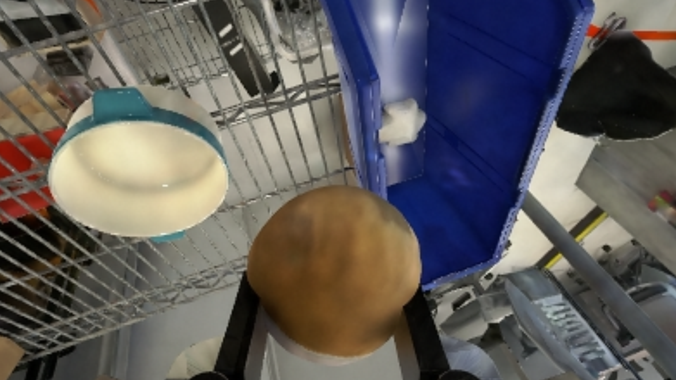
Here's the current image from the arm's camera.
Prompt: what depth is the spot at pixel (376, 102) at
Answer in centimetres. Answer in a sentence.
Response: From the viewpoint of this photo, the spot at pixel (376, 102) is 19.0 cm away.

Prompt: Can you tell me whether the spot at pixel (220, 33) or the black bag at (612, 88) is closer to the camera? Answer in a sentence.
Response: Of the spot at pixel (220, 33) and the black bag at (612, 88), the shallower in depth is the spot at pixel (220, 33).

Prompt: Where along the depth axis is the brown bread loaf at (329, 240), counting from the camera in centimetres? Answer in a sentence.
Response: From the viewpoint of this photo, the brown bread loaf at (329, 240) is 9.0 cm away.

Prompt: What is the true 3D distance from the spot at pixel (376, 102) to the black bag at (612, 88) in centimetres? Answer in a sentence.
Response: From the spot at pixel (376, 102) to the black bag at (612, 88) it is 163.7 cm.

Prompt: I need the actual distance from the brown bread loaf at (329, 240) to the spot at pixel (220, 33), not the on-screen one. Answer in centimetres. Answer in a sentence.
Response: In the real scene, the brown bread loaf at (329, 240) and the spot at pixel (220, 33) are separated by 74.2 cm, point to point.

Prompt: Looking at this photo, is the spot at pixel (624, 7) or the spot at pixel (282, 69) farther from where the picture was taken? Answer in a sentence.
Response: Depth comparison of the spot at pixel (624, 7) and the spot at pixel (282, 69): the farther is the spot at pixel (624, 7).

